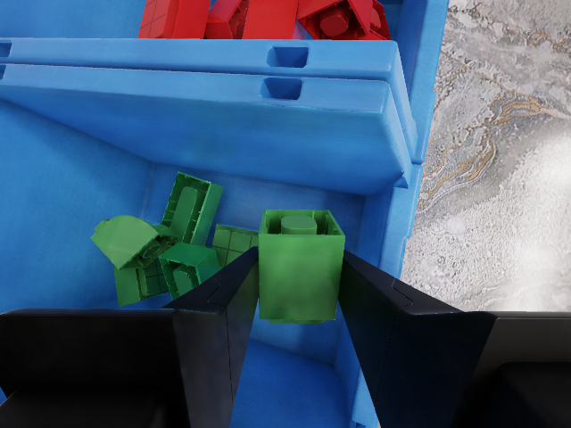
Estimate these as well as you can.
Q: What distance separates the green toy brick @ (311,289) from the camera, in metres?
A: About 0.092 m.
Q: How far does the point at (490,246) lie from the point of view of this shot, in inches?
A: Around 6.3 in.
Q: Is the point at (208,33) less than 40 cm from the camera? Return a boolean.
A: true
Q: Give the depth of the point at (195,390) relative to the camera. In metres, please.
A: Depth: 0.043 m.
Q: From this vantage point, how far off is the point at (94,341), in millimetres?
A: It's roughly 34 mm from the lens.
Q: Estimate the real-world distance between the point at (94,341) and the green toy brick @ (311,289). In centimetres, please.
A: My estimate is 7.0 cm.
